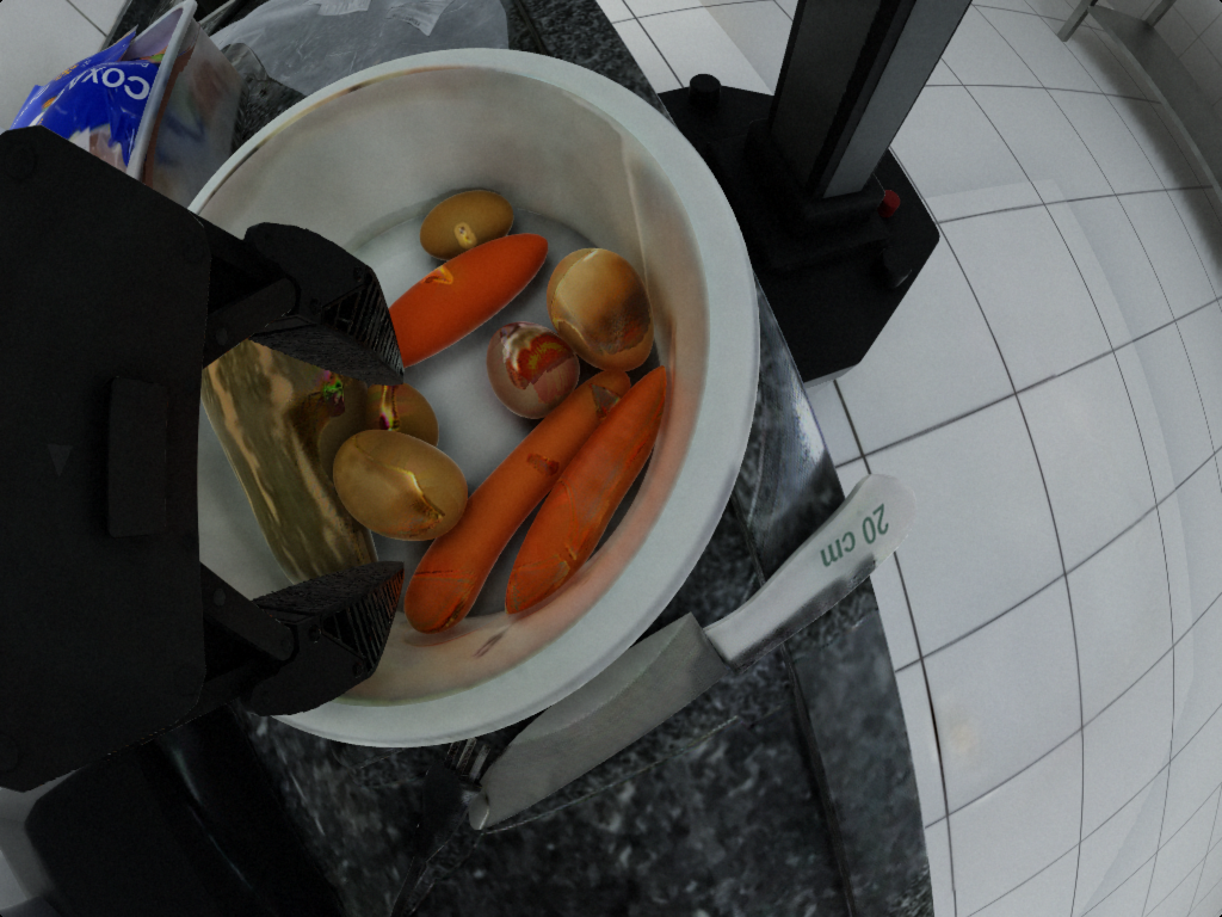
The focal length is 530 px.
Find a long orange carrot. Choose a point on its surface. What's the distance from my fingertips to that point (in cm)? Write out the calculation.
Where the fingertips would meet: at (399, 473), depth: about 19.2 cm
Long orange carrot: at (622, 434), depth: about 20.0 cm
Ahead = object depth - fingertip depth = 20.0 - 19.2 = 0.8 cm
Right of the fingertips: about 8.6 cm
Down from the fingertips: about -1.5 cm
Distance = sqrt(ahead^2 + right^2 + down^2) = sqrt(0.8^2 + 8.6^2 + (-1.5)^2) = 8.8 cm
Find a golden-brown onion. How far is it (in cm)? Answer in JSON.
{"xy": [602, 299], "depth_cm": 19.2}
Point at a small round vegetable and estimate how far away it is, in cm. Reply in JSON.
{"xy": [551, 368], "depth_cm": 19.8}
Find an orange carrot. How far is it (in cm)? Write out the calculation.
Location: (446, 576)
Edges: (413, 629), (597, 373)
Size in pixels = sqrt((597 - 413)^2 + (629 - 373)^2) = 315 px
Actual size: about 12.8 cm
Depth = focal length * actual size / size in pixels = 530 * 12.8 / 315 = 21.5 cm
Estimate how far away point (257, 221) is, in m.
0.189
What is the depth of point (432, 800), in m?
0.201
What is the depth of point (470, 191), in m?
0.224
